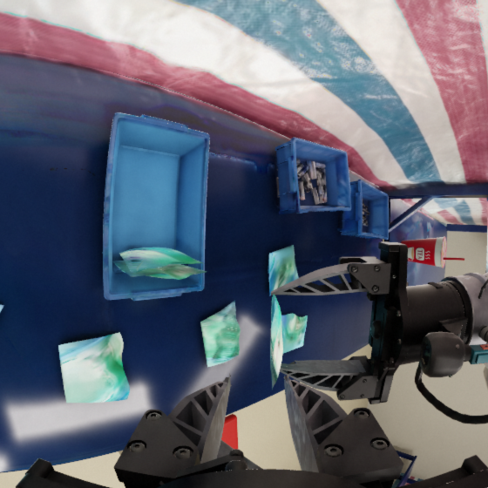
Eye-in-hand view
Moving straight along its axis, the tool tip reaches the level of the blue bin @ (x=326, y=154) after 30.1 centimeters.
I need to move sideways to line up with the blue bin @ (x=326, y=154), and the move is 10.7 centimeters to the right.
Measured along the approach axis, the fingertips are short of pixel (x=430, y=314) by 4.5 centimeters.
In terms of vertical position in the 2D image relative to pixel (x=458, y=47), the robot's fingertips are further down.
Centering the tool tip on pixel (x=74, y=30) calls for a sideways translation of 14.9 centimeters to the left.
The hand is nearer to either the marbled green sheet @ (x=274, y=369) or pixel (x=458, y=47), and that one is the marbled green sheet @ (x=274, y=369).
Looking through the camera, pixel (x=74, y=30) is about 15.8 centimeters away.
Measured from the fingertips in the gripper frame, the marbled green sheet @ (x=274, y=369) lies 1.2 centimeters to the right, 2.3 centimeters down and 4.2 centimeters forward.
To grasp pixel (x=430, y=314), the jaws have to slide right.
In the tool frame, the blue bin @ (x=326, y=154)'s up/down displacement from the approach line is 18.6 centimeters up.
